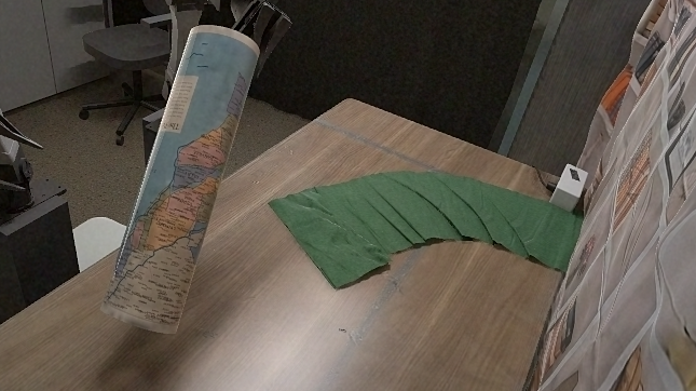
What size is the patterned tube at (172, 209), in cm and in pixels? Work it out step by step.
Physical size ≈ 44.8 cm
Edge pixels: (136, 325), (229, 28)
Apparent size = √((229 − 136)² + (325 − 28)²) = 311 px
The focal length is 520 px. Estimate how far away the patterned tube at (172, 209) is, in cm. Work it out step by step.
Depth = focal length × physical size / apparent size = 520 × 44.8 / 311 = 74.9 cm
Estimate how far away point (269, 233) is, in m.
1.092
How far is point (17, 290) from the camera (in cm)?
110.3
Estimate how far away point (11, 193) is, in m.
1.040
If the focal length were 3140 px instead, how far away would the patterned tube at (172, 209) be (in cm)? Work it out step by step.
Depth = focal length × physical size / apparent size = 3140 × 44.8 / 311 = 452.3 cm
